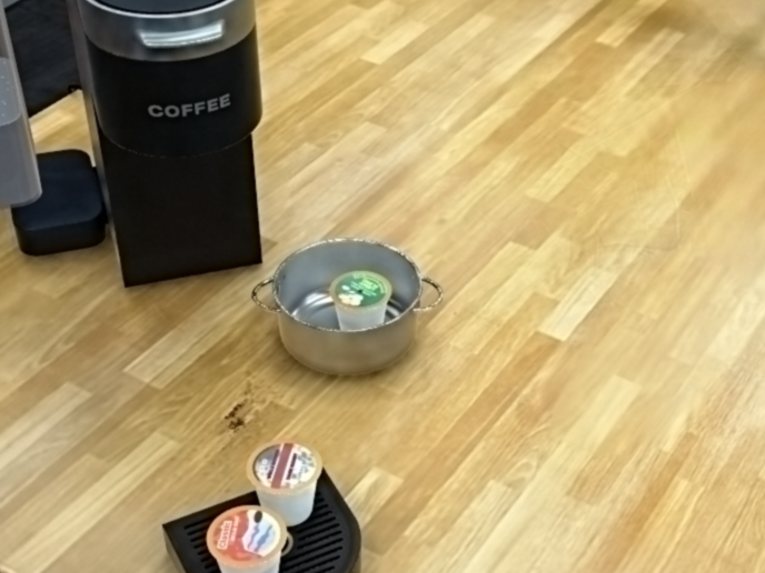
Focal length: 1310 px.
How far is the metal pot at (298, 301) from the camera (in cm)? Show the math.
Actual size: about 12.8 cm
Edges: (293, 356), (399, 251)
Size in pixels = sqrt((399 - 293)^2 + (356 - 251)^2) = 149 px
Depth = focal length * actual size / size in pixels = 1310 * 12.8 / 149 = 112.5 cm
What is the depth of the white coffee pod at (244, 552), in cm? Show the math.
Actual size: about 4.7 cm
Edges: (219, 565), (286, 532)
Size in pixels = sqrt((286 - 219)^2 + (565 - 532)^2) = 75 px
Depth = focal length * actual size / size in pixels = 1310 * 4.7 / 75 = 82.1 cm
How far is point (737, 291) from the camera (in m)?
1.171
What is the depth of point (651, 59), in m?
1.481
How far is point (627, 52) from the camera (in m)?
1.490
